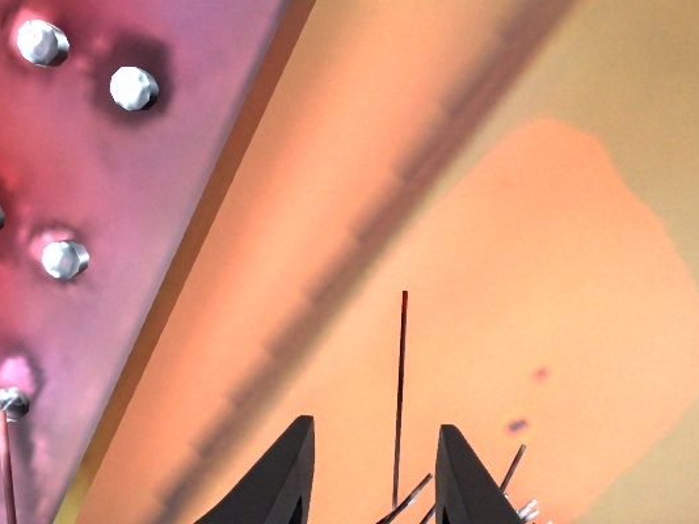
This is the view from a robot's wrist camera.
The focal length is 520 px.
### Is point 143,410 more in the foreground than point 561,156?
No

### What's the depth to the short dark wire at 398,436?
132 millimeters

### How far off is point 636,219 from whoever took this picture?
116 millimeters

